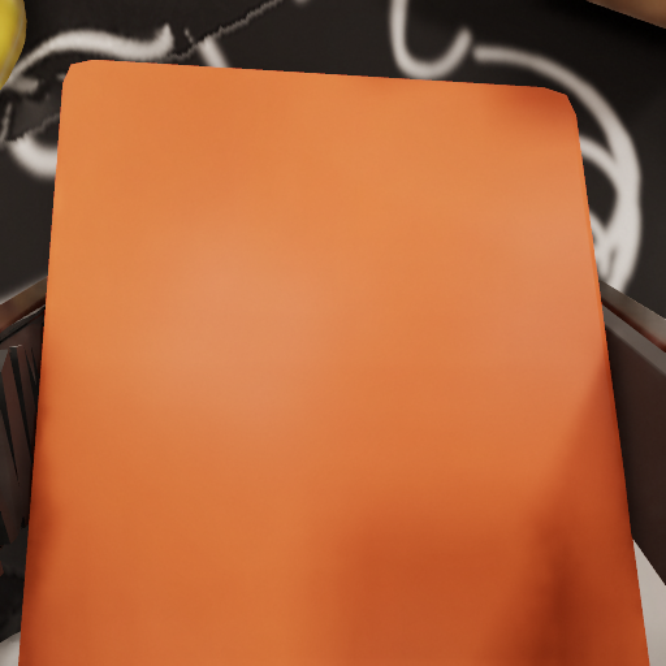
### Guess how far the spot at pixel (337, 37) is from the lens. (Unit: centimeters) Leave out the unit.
14.9

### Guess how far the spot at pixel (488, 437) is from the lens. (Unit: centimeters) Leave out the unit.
6.4

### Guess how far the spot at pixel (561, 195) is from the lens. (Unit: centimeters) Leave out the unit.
7.0

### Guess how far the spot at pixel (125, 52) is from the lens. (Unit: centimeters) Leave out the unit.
14.8

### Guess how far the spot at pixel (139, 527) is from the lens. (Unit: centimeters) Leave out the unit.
6.1

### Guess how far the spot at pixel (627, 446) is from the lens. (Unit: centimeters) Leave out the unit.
6.3

